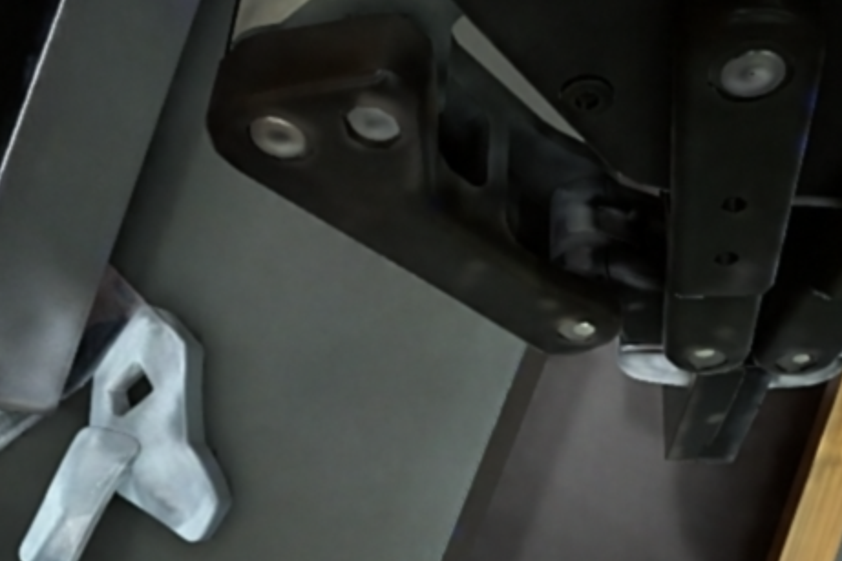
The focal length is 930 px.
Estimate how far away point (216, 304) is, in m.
0.357
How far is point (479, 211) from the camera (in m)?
0.105
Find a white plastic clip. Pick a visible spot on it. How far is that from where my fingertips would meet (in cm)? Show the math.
Where the fingertips would meet: pixel (693, 402), depth ~ 17.4 cm
White plastic clip: pixel (147, 474), depth ~ 33.6 cm
Forward = object depth - fingertip depth = 33.6 - 17.4 = 16.2 cm
Right of the fingertips ~ -17.4 cm
Down from the fingertips ~ 2.9 cm
Straight-line distance = sqrt(forward**2 + right**2 + down**2) = sqrt(16.2**2 + (-17.4)**2 + 2.9**2) = 24.0 cm
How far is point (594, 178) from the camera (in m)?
0.128
